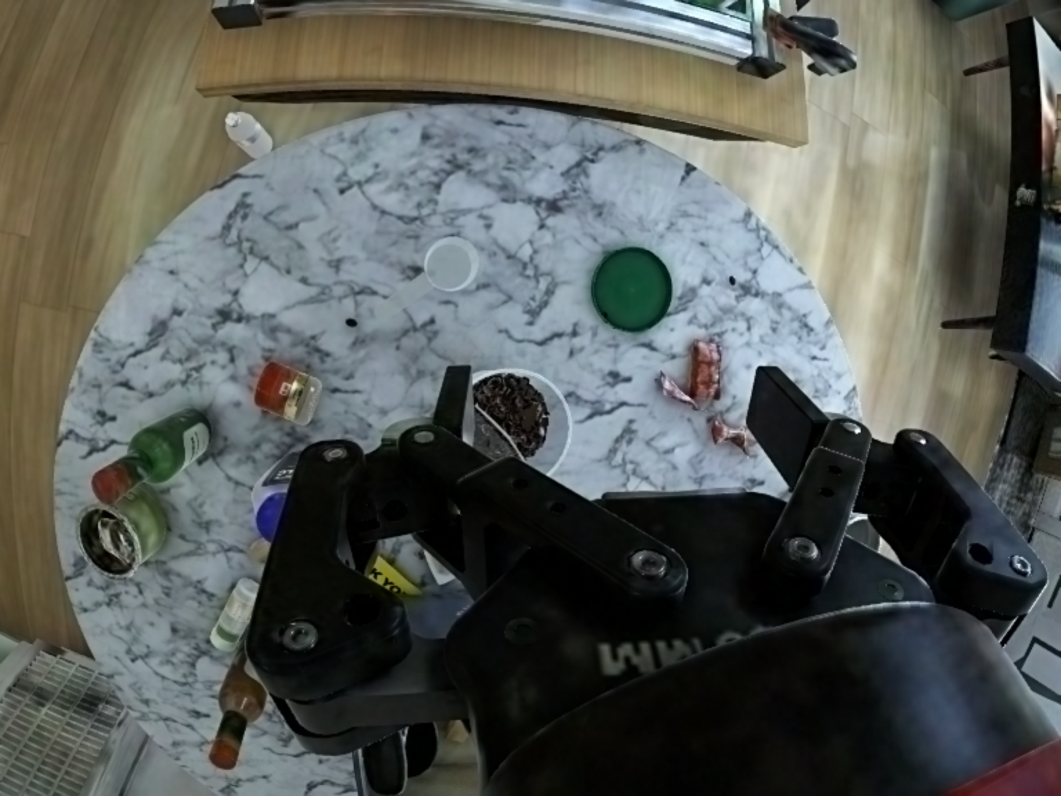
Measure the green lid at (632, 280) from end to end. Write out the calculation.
Actual span ~ 8.8 cm
Endpoints: (632, 245), (632, 333)
Span in pixels = 333 - 245 = 88 px
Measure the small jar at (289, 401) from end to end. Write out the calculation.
Actual span ~ 4.2 cm
Endpoints: (283, 417), (301, 372)
Span in pixels = sqrt((301 - 283)**2 + (417 - 372)**2) = 48 px
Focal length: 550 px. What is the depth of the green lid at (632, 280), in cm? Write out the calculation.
Distance = focal length * actual span / span in pixels = 550 * 8.8 / 88 = 55.0 cm
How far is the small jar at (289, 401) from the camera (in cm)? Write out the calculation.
Distance = focal length * actual span / span in pixels = 550 * 4.2 / 48 = 48.1 cm
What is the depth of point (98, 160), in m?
0.970
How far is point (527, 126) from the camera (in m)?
0.484
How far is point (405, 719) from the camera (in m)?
0.071
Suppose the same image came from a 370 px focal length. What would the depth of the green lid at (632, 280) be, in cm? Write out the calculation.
Distance = focal length * actual span / span in pixels = 370 * 8.8 / 88 = 37.0 cm
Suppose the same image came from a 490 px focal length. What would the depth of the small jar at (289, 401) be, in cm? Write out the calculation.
Distance = focal length * actual span / span in pixels = 490 * 4.2 / 48 = 42.9 cm
